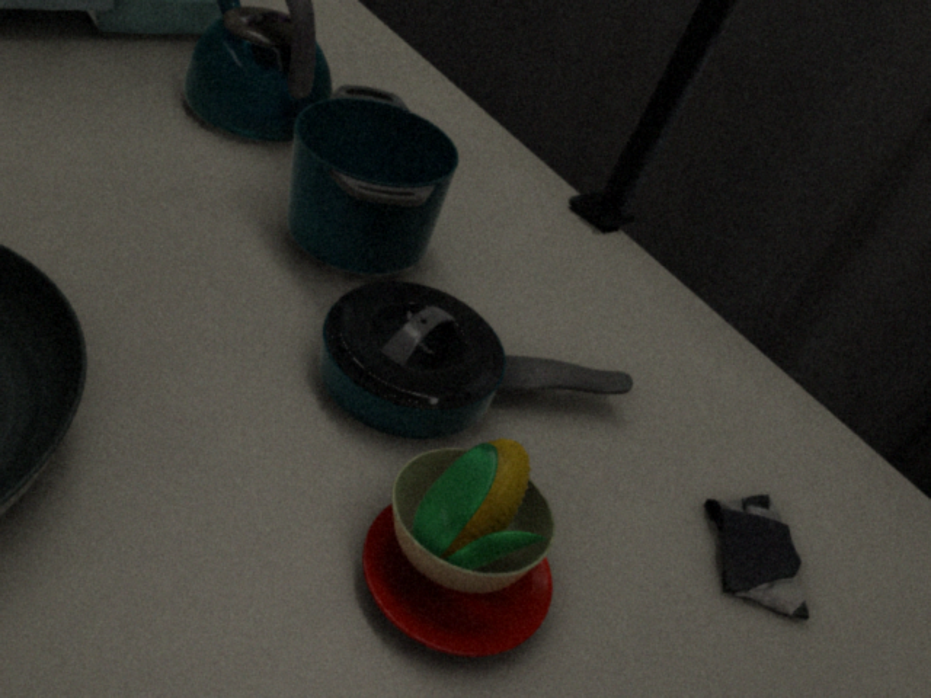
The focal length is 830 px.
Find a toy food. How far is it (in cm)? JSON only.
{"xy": [456, 506], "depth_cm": 38.8}
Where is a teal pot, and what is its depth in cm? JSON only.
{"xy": [386, 205], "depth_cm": 54.2}
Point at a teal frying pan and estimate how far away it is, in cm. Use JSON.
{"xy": [393, 418], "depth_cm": 47.0}
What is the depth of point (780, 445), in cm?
57.0
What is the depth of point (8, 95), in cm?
63.7
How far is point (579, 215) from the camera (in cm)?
73.2
